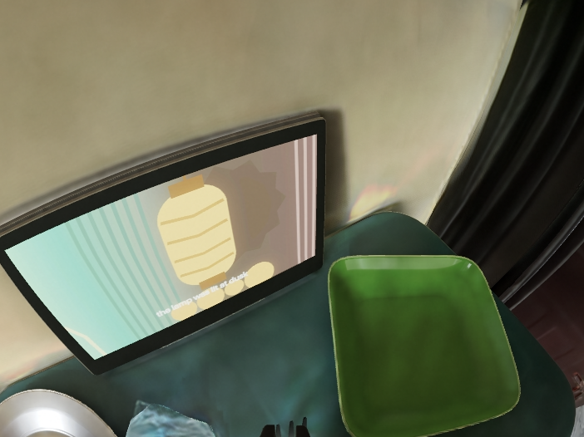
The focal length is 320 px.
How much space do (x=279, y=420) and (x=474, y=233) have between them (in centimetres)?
56.9

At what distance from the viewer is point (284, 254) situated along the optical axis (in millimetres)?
311

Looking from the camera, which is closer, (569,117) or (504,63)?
(569,117)

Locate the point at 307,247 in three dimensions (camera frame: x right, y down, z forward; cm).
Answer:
(1.6, 2.9, 32.5)

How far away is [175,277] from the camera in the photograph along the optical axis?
248 millimetres

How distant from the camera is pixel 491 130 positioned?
0.467 meters

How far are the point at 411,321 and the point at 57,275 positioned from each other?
35.8cm

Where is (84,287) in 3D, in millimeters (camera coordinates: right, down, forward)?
(-156, 51, 201)

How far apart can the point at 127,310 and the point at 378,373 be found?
253 millimetres

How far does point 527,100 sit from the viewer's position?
1.299 ft

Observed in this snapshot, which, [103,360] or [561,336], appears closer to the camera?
[103,360]

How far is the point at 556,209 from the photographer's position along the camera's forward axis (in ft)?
1.477

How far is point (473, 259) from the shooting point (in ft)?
2.052

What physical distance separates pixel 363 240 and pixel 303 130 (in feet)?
0.742

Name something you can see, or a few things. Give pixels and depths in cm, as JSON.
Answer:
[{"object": "green square tray", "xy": [410, 336], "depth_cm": 33.3}, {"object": "black tablet", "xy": [170, 217], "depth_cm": 22.0}]

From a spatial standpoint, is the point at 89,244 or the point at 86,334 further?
the point at 86,334

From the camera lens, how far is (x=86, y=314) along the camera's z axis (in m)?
0.212

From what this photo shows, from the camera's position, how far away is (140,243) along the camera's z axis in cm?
21.5
